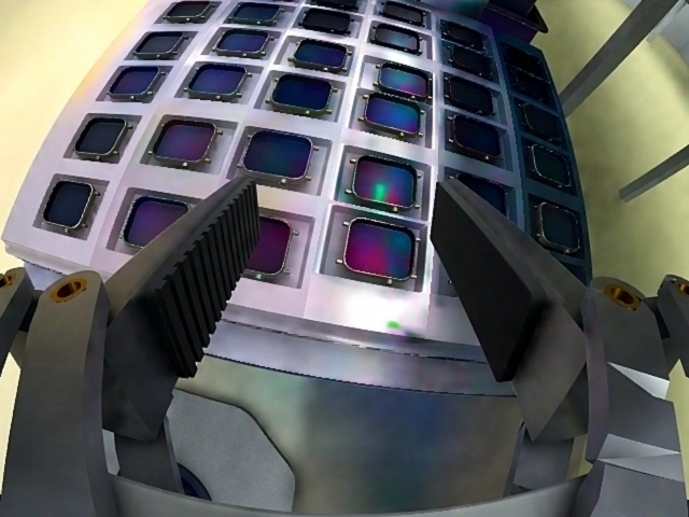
proximity winner the spot at pixel 518,124 vs the spot at pixel 238,138: The spot at pixel 238,138.
proximity winner the spot at pixel 446,387 vs the spot at pixel 261,279: The spot at pixel 261,279.
proximity winner the spot at pixel 266,324 vs the spot at pixel 366,378: The spot at pixel 266,324.
the watch case near 385,247 depth from viewpoint: 21.8 centimeters.
the spot at pixel 440,270 distance from lens: 22.5 centimeters.
range the spot at pixel 266,324 to the watch case near 385,247: 9.2 centimeters.
